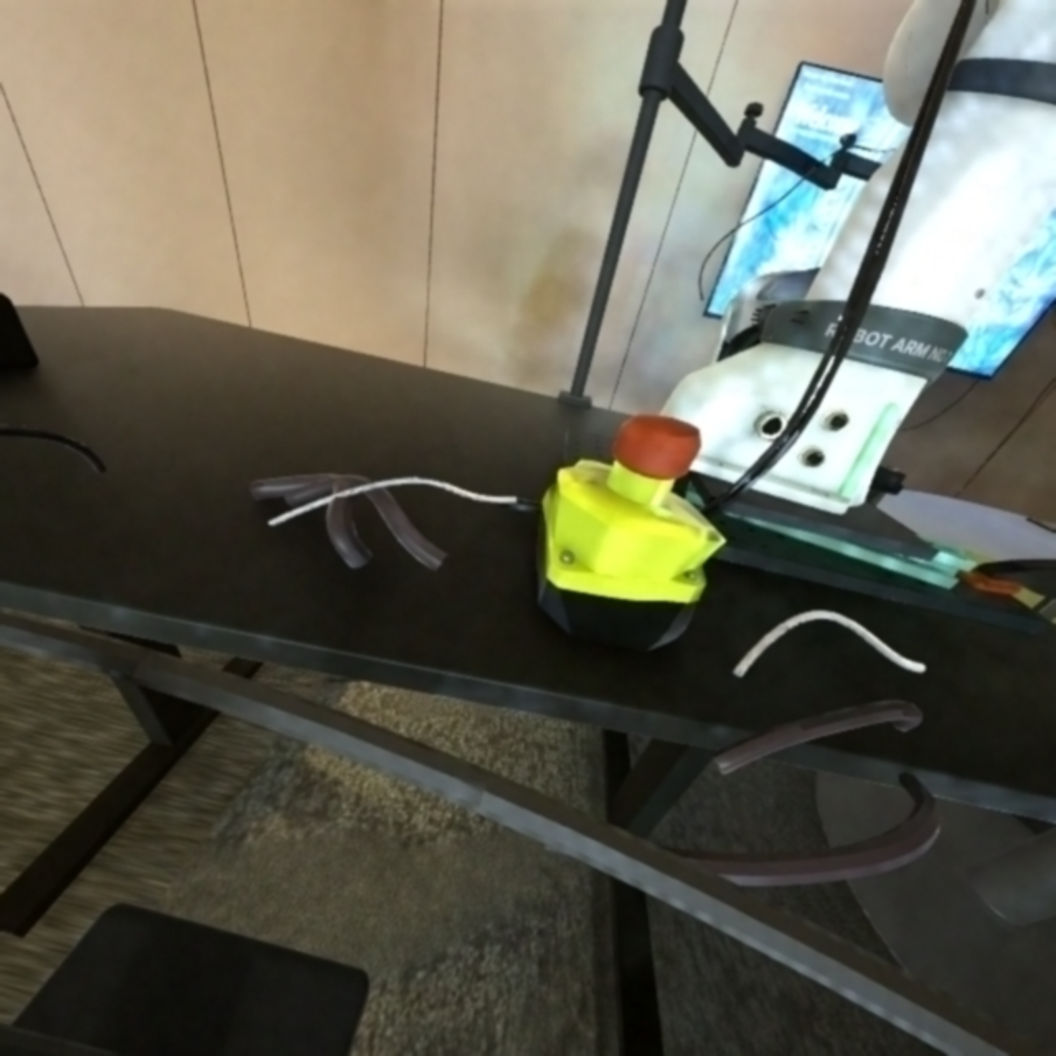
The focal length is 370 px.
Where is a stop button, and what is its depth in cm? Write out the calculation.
Position in the image: (647, 584)
Edges: (608, 643), (656, 414)
Size in the image = √((656 − 608)² + (643 − 414)²) = 234 px
Physical size ≈ 11.0 cm
Distance from the camera = focal length × physical size ÷ size in the image = 370 × 11.0 ÷ 234 = 17.4 cm
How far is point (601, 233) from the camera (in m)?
1.482
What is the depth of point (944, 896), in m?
0.835
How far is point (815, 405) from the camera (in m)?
0.229
